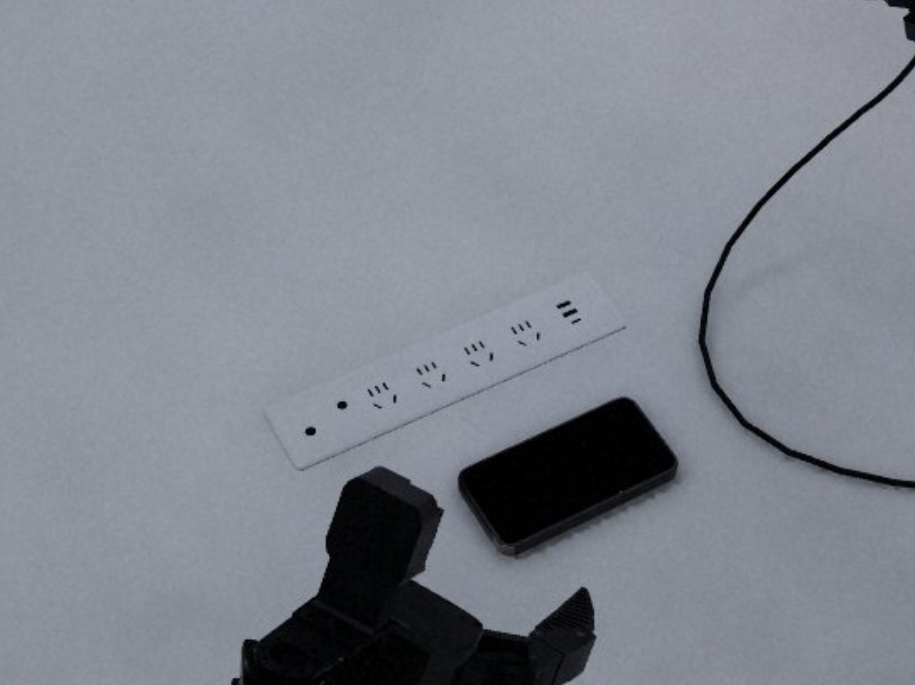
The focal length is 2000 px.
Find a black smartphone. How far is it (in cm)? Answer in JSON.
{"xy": [596, 474], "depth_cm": 147.7}
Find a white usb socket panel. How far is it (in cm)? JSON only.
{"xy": [488, 356], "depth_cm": 155.9}
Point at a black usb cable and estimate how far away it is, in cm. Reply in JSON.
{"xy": [860, 112], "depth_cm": 152.3}
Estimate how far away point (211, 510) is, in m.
1.456
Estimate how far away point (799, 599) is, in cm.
143.3
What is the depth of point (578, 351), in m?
1.572
